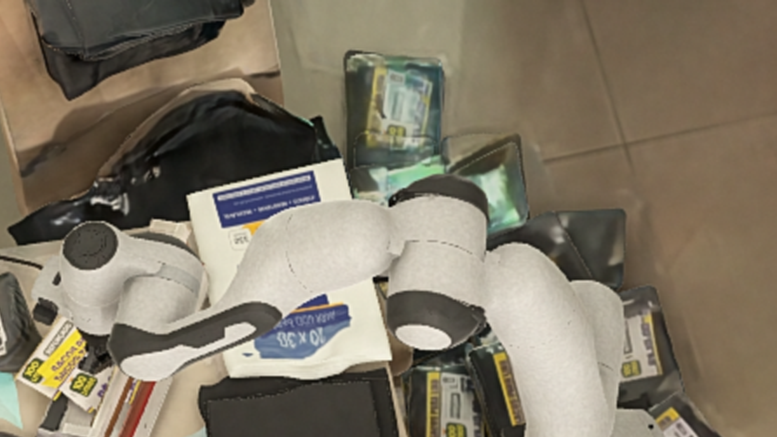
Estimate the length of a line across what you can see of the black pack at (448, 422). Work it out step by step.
Real span ≈ 11.8 cm
Endpoints: (409, 424), (484, 421)
Span in the image = √((484 − 409)² + (424 − 421)²) = 75 px
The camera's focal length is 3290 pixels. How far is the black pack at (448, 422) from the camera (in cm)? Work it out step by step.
Depth = focal length × real span / span in the image = 3290 × 11.8 / 75 = 517.6 cm
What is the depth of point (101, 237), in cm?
409.6
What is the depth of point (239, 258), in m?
4.625
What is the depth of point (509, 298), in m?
3.927
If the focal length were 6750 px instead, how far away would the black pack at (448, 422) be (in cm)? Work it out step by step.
Depth = focal length × real span / span in the image = 6750 × 11.8 / 75 = 1062.0 cm
